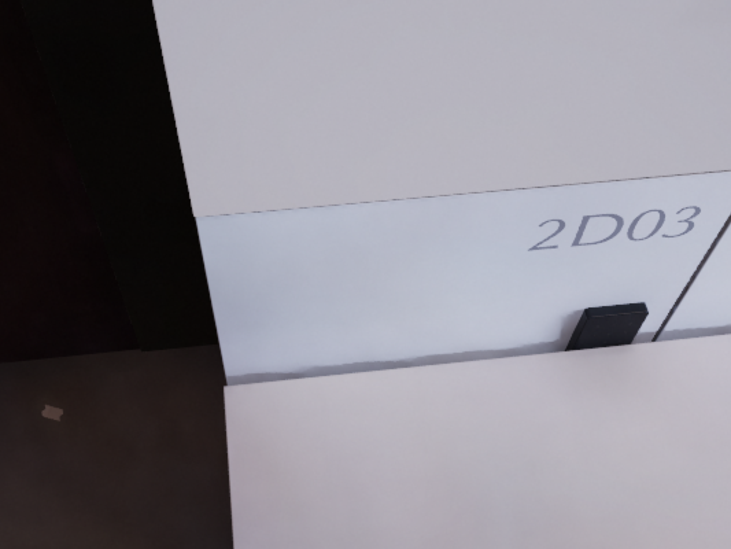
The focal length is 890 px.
Let me check the distance from the point at column 661, row 470 to the point at column 637, row 30. (Unit: cm) No need to be exact. Format: JSON
Answer:
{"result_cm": 38}
From the camera's point of view, which is nearer: the point at column 637, row 30 or the point at column 211, row 345? Format: JSON
Answer:
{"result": "point at column 637, row 30"}
Camera distance of the point at column 661, row 470? (Unit: cm) No need to be exact. Format: JSON
Answer:
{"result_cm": 71}
Give the depth of the point at column 525, row 321 relative to the camera. (Unit: cm) No need to be exact. Format: JSON
Answer:
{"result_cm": 74}
What's the depth of the point at column 468, row 538 in this frame? (Unit: cm) No need to be exact. Format: JSON
Answer:
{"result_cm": 67}
the camera and the point at column 107, row 533 less than 230cm apart? Format: JSON
Answer:
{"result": true}
